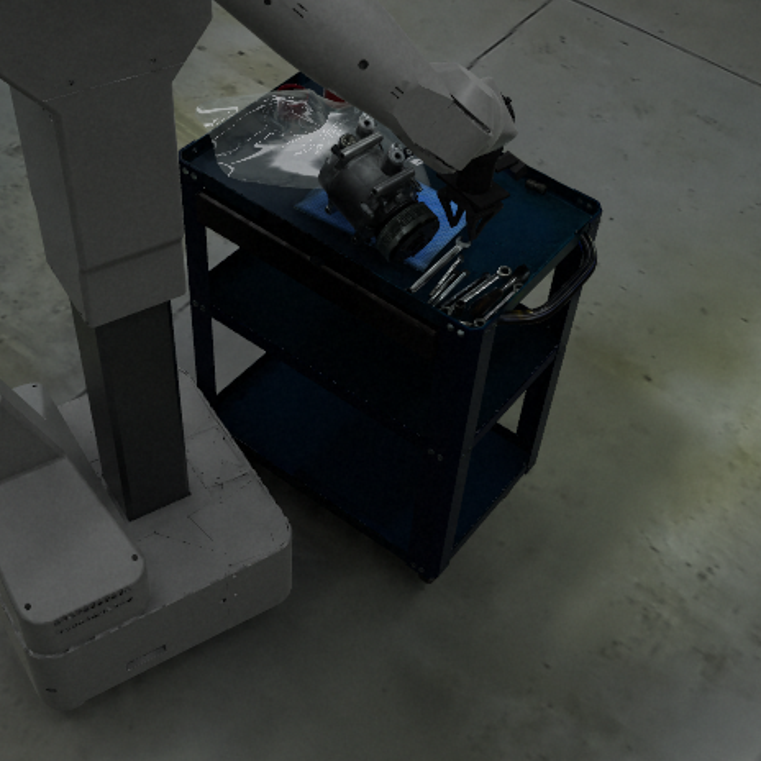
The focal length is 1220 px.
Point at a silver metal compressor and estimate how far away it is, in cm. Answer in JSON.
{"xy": [376, 176], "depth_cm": 188.5}
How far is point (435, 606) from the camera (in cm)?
244.9
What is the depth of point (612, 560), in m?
2.572
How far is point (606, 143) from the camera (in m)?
3.473
